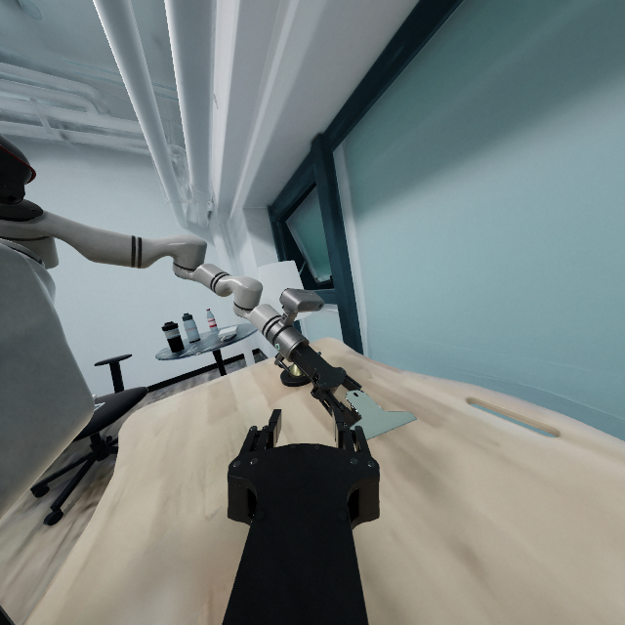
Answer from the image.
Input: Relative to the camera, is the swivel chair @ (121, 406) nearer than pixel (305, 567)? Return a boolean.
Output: false
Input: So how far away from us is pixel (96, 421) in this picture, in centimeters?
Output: Roughly 121.3 cm.
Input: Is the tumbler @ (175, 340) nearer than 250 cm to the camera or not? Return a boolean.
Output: true
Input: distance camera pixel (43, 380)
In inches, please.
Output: Around 8.2 in.
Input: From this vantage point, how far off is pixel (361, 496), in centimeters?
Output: I'd say 10.2 cm.
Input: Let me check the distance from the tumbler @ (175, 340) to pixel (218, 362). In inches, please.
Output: About 16.1 in, straight-line.
